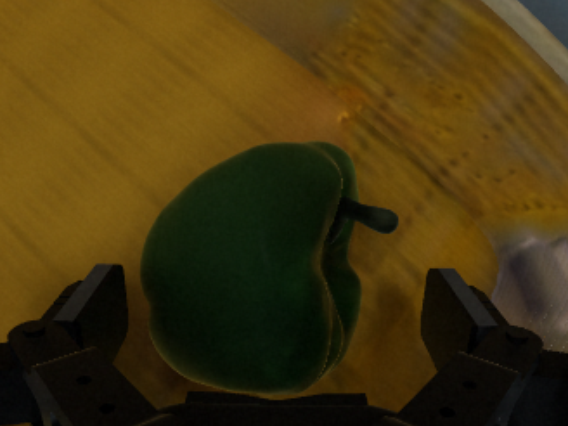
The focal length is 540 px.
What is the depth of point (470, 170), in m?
0.179
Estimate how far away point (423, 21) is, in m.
0.157
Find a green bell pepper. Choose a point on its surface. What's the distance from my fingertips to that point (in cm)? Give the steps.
Where the fingertips would meet: at (275, 289), depth ≈ 15.5 cm
Green bell pepper: at (248, 257), depth ≈ 12.2 cm
Ahead = object depth − fingertip depth = 12.2 − 15.5 = -3.3 cm
Right of the fingertips ≈ -0.8 cm
Down from the fingertips ≈ -0.9 cm
Distance = √(ahead² + right² + down²) = √((-3.3)² + (-0.8)² + (-0.9)²) = 3.5 cm
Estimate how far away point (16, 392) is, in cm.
10.3
